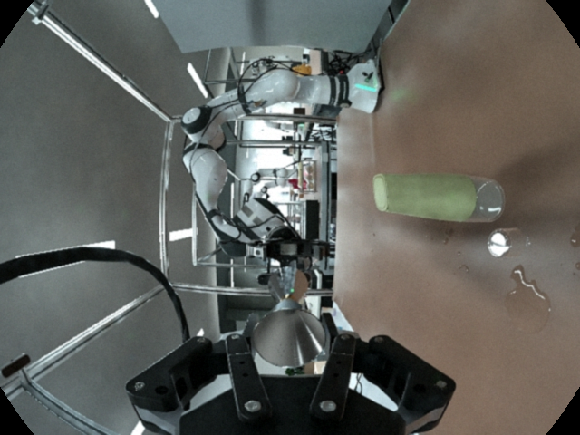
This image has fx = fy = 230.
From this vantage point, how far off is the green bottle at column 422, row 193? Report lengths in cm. 25.9 centimetres
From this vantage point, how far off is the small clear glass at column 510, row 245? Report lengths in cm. 20.6 centimetres
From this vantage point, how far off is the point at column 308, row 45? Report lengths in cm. 141.1 centimetres
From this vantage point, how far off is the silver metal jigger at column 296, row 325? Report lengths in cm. 17.4 centimetres
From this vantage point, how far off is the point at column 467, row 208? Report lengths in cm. 25.7 centimetres
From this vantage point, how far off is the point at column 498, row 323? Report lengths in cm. 24.0 centimetres
